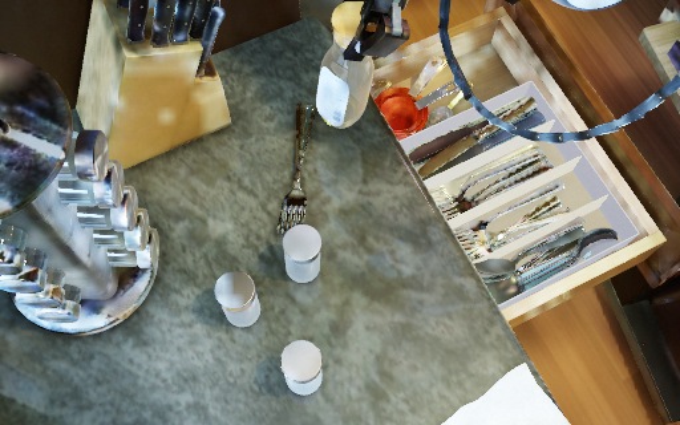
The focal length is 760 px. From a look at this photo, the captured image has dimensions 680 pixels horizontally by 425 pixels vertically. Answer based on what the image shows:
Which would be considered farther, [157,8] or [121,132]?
[121,132]

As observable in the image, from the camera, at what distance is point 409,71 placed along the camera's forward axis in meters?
1.211

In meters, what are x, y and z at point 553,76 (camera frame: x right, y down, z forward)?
(0.329, -0.210, 1.179)

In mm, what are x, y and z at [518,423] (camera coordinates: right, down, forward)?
(204, 241, 873)

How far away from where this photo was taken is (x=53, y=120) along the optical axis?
2.095 ft

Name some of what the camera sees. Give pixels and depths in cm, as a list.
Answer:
- red measuring cup [404,120]: 118.8 cm
- metal utensil [543,193]: 114.4 cm
- bottle [339,110]: 90.8 cm

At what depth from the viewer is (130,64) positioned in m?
0.809

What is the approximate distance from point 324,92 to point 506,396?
0.413 m

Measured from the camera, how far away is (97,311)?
0.895m

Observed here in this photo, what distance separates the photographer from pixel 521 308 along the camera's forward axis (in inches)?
40.05

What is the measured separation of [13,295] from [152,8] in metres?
0.373

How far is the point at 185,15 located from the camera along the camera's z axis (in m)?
0.795

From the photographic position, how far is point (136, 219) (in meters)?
0.789

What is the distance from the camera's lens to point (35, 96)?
0.646 m

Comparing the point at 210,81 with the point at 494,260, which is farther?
the point at 494,260

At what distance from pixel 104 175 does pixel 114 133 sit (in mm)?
244

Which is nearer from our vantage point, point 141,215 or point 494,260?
point 141,215

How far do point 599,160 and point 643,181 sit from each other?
0.219 feet
